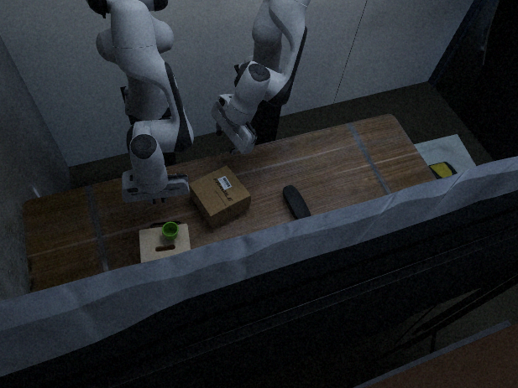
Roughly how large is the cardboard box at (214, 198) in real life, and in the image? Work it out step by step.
Actual size: about 17.3 cm
Endpoints: (198, 207), (242, 183)
Apparent size = sqrt((242 - 198)^2 + (207 - 183)^2) = 50 px
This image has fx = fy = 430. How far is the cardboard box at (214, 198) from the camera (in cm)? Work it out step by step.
Depth = focal length * actual size / apparent size = 430 * 17.3 / 50 = 148.8 cm
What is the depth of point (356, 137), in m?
1.75
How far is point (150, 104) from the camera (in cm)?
164.3
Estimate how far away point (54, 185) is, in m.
2.06
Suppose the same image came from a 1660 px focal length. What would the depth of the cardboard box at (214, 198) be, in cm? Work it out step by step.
Depth = focal length * actual size / apparent size = 1660 * 17.3 / 50 = 574.4 cm
